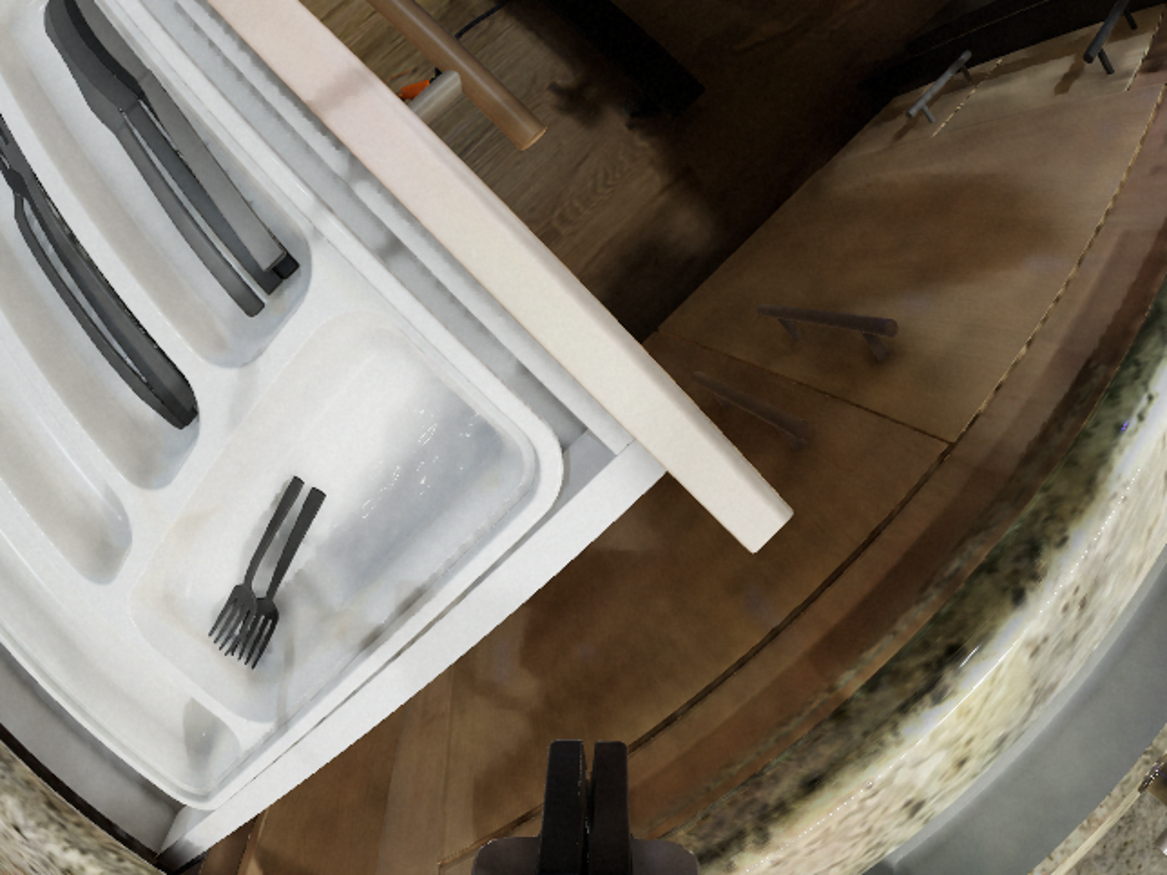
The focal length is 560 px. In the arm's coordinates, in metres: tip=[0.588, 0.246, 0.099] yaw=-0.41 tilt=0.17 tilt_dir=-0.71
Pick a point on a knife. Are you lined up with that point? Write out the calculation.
Knife: pixel (200, 165)
Where the gripper would land: (551, 549)
Gap right in the image ≈ -0.137 m
Gap up in the image ≈ 0.154 m
Image right, in the arm's axes = (cos(yaw), sin(yaw)) = (cos(-0.41), sin(-0.41)) = (0.917, -0.399)
Image up, in the arm's axes = (-sin(yaw), cos(yaw)) = (0.399, 0.917)
Move = gap right × image right + gap up × image up = -0.137 × (0.917, -0.399) + 0.154 × (0.399, 0.917) = (-0.064, 0.196) m
Target = tip + move = (0.588, 0.246) + (-0.064, 0.196) = (0.524, 0.442) m
Length of the move = √((-0.064)² + 0.196²) = 0.206 m
Lined up (within 0.02 m)? 0.206 ≥ 0.02, so no
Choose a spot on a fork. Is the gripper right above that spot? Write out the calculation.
Fork: pixel (281, 567)
Where the gripper would land: (551, 549)
Gap right in the image ≈ -0.116 m
Gap up in the image ≈ -0.011 m
Image right, in the arm's axes = (cos(yaw), sin(yaw)) = (cos(-0.41), sin(-0.41)) = (0.917, -0.399)
Image up, in the arm's axes = (-sin(yaw), cos(yaw)) = (0.399, 0.917)
Move = gap right × image right + gap up × image up = -0.116 × (0.917, -0.399) + (-0.011) × (0.399, 0.917) = (-0.111, 0.036) m
Target = tip + move = (0.588, 0.246) + (-0.111, 0.036) = (0.477, 0.282) m
Length of the move = √((-0.111)² + 0.036²) = 0.117 m
Lined up (within 0.02 m)? 0.117 ≥ 0.02, so no
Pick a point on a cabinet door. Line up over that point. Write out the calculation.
Cabinet door: pixel (932, 305)
Where the gripper would land: (551, 549)
Gap right in the image ≈ 0.280 m
Gap up in the image ≈ 0.092 m
Image right, in the arm's axes = (cos(yaw), sin(yaw)) = (cos(-0.41), sin(-0.41)) = (0.917, -0.399)
Image up, in the arm's axes = (-sin(yaw), cos(yaw)) = (0.399, 0.917)
Move = gap right × image right + gap up × image up = 0.280 × (0.917, -0.399) + 0.092 × (0.399, 0.917) = (0.293, -0.027) m
Target = tip + move = (0.588, 0.246) + (0.293, -0.027) = (0.881, 0.219) m
Length of the move = √(0.293² + (-0.027)²) = 0.294 m
Lined up already (within 0.02 m)? 0.294 ≥ 0.02, so no
